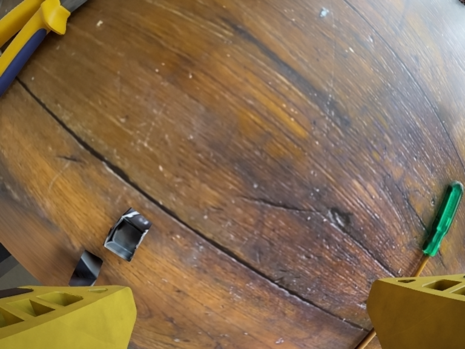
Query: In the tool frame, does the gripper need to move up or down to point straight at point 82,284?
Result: down
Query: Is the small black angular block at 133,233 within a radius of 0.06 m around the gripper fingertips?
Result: no
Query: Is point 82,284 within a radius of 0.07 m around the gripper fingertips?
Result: no
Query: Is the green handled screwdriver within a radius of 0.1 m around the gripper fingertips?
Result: no
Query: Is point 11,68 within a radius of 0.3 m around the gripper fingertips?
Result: yes
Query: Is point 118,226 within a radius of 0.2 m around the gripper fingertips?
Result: yes
